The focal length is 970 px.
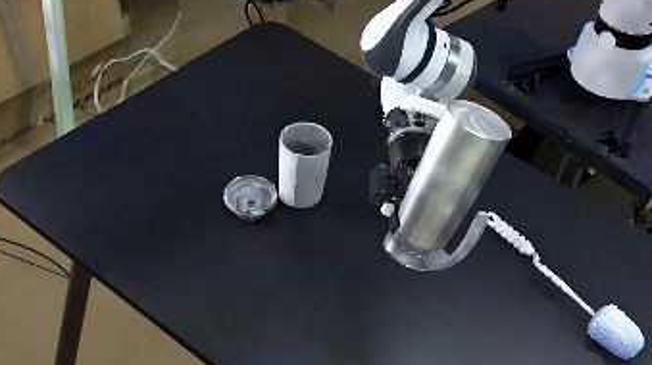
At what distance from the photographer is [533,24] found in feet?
6.564

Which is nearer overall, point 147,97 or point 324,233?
point 324,233

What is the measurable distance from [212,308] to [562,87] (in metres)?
0.823

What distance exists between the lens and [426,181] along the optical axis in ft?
4.227

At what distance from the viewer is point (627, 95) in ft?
5.831

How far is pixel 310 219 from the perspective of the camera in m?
1.616

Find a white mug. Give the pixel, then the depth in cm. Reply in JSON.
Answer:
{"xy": [302, 139], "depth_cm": 161.9}

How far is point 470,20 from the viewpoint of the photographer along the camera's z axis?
1986 mm

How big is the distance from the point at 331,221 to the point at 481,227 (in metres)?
0.391

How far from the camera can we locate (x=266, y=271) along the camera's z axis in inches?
60.24

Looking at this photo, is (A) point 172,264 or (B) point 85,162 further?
(B) point 85,162

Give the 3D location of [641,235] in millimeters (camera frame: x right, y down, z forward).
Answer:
(547, 93, 1653)

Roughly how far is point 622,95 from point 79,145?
0.982 meters

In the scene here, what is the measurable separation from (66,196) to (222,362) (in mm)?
411

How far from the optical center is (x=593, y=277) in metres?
1.575

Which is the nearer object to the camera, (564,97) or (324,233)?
(324,233)

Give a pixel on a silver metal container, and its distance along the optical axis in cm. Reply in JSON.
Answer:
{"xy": [476, 131], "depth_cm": 123.0}

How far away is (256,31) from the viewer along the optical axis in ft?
6.481

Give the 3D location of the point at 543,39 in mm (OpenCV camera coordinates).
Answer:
(447, -295, 1964)
